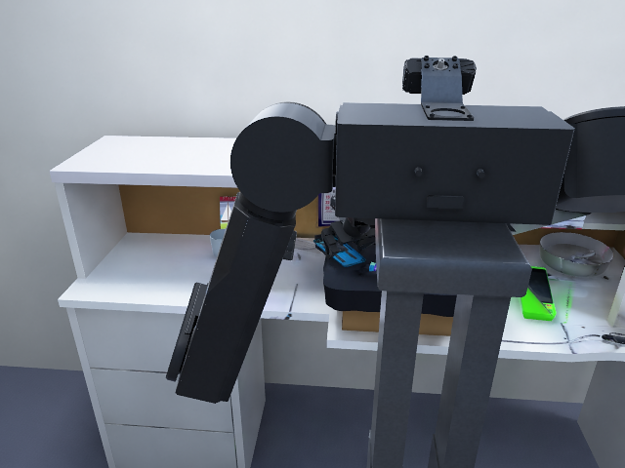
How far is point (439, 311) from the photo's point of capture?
3.876 ft

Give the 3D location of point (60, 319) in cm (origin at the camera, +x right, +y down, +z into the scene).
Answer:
(-104.1, 35.2, 208.7)

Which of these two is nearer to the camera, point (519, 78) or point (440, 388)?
point (519, 78)

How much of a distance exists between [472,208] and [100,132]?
1454 millimetres

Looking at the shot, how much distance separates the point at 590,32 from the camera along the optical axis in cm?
143.4

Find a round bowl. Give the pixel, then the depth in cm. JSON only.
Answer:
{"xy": [572, 269], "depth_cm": 148.6}

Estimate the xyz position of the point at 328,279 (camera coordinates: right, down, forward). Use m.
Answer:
(0.039, 0.109, 1.212)

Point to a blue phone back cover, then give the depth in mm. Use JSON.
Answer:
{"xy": [342, 259], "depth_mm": 1294}

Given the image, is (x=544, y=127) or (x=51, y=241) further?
(x=51, y=241)

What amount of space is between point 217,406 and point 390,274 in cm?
119.2

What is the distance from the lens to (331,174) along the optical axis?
0.618 metres

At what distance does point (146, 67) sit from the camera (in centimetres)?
158.6

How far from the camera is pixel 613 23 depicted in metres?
1.419

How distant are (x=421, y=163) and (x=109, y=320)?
1.156 metres

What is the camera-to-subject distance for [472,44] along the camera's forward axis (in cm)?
147.5

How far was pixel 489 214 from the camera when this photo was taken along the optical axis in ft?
1.976

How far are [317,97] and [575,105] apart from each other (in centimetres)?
78.1

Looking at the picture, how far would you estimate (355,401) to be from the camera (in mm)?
2059

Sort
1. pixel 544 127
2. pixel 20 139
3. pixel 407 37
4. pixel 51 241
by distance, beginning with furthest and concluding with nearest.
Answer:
1. pixel 51 241
2. pixel 20 139
3. pixel 407 37
4. pixel 544 127
